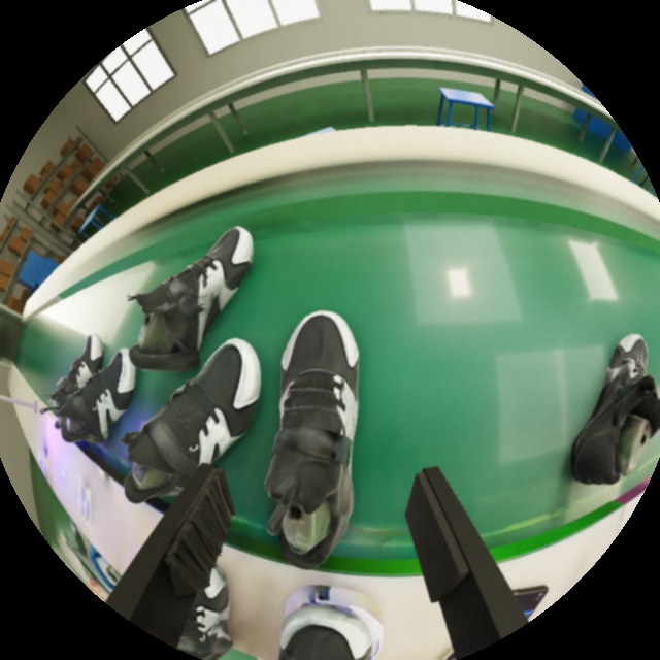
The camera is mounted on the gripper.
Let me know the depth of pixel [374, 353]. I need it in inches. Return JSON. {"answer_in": 10.4}
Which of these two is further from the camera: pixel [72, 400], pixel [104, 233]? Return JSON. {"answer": "pixel [104, 233]"}
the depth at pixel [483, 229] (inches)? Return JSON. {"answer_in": 11.3}
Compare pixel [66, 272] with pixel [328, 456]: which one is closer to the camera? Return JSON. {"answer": "pixel [328, 456]"}
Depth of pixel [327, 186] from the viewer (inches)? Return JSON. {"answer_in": 12.5}
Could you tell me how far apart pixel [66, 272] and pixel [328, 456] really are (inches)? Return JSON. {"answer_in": 51.1}
